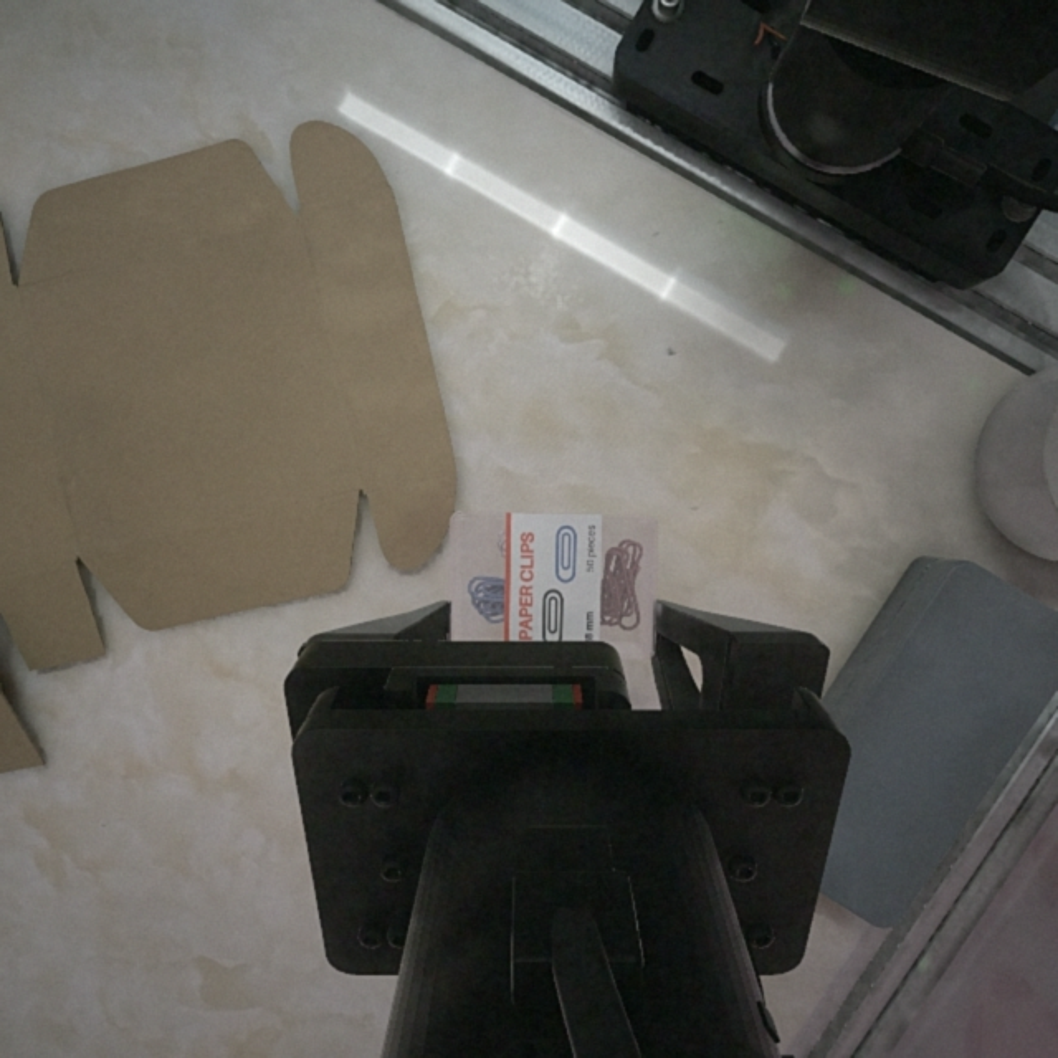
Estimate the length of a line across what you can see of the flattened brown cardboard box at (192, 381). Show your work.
True size ≈ 23.4 cm
Edge pixels: (142, 163), (245, 609)
Size in pixels = √((245 − 142)² + (609 − 163)²) = 458 px
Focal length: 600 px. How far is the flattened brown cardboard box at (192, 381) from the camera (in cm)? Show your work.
Depth = focal length × true size ÷ size in pixels = 600 × 23.4 ÷ 458 = 30.7 cm
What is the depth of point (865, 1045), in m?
0.34
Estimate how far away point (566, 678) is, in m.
0.12
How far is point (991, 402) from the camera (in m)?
0.29
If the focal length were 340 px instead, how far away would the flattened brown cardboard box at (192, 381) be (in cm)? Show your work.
Depth = focal length × true size ÷ size in pixels = 340 × 23.4 ÷ 458 = 17.4 cm
